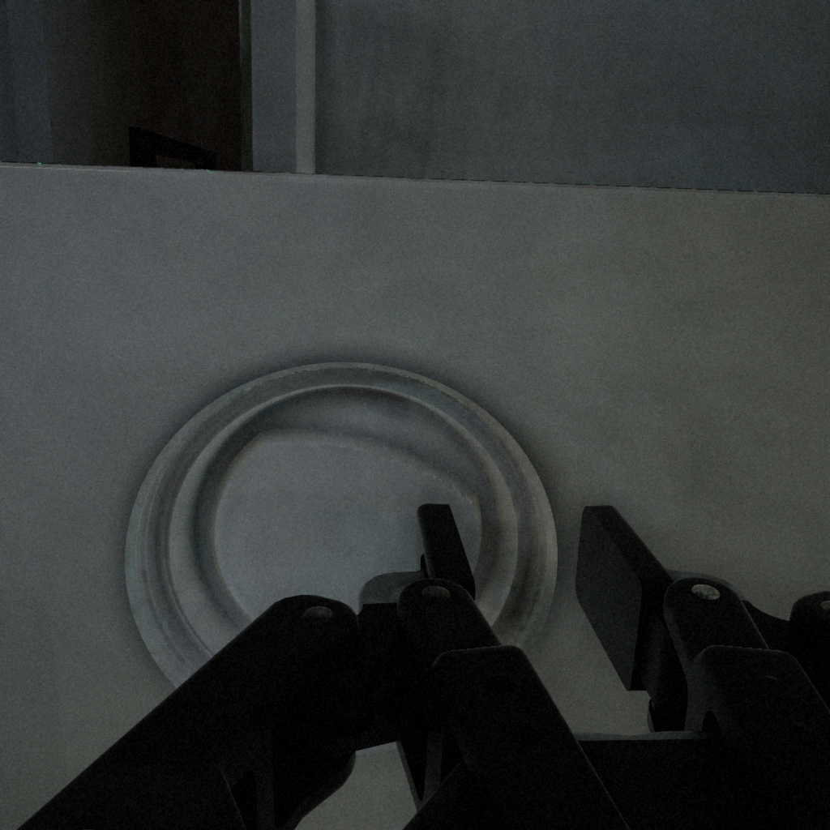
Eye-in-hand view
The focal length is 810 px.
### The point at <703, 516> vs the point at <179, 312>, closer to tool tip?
The point at <703, 516>.

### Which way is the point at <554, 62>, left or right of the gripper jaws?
Right.

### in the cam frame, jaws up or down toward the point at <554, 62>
Up.

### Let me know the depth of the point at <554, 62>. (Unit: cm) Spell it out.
Thirty-one centimetres.

